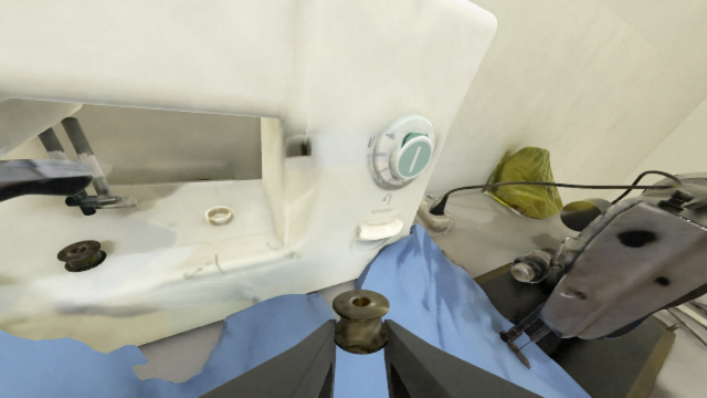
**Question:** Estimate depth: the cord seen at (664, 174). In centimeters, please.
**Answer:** 31.5 cm, roughly.

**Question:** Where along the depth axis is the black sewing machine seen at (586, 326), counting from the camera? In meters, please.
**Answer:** I'd estimate 0.193 m.

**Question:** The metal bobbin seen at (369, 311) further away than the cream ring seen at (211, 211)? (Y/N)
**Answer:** N

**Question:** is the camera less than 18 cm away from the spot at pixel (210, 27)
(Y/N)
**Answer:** Y

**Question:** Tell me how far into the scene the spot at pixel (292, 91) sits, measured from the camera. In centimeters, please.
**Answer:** Its depth is about 13.5 cm.

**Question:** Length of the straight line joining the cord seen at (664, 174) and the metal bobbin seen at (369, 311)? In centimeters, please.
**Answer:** About 51.0 cm, straight-line.

